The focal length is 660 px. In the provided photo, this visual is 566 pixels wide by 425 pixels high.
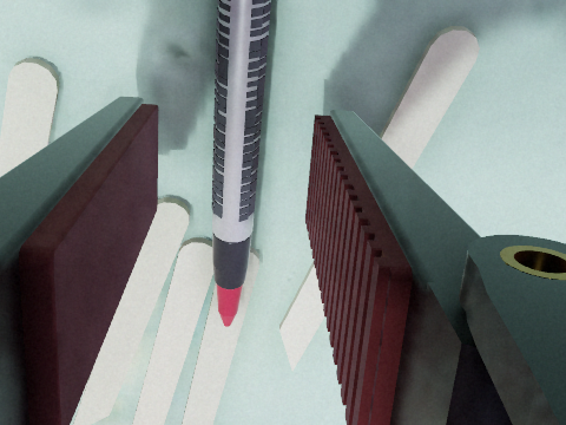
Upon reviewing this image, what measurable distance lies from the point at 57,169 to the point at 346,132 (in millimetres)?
48

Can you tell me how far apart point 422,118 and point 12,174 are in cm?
8.6

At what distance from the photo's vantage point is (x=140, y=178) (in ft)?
0.348

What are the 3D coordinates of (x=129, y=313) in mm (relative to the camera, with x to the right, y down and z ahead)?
(-41, 27, 172)

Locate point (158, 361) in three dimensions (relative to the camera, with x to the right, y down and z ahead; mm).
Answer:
(-35, 42, 186)

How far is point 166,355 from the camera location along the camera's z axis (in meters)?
0.184

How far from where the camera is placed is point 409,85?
0.130 meters

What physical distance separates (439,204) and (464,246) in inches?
0.48

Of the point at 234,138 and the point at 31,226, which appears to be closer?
the point at 31,226

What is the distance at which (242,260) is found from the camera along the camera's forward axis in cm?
15.0

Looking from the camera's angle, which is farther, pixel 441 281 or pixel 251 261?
pixel 251 261

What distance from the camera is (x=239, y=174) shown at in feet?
0.437

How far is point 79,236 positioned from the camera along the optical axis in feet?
0.221

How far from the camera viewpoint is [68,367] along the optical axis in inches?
2.60

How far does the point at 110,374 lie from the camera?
0.189m

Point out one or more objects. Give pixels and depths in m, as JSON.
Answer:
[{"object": "marker pen", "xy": [236, 189], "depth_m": 0.136}, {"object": "wooden craft stick", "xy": [160, 378], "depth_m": 0.191}]

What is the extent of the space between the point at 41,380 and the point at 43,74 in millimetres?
82
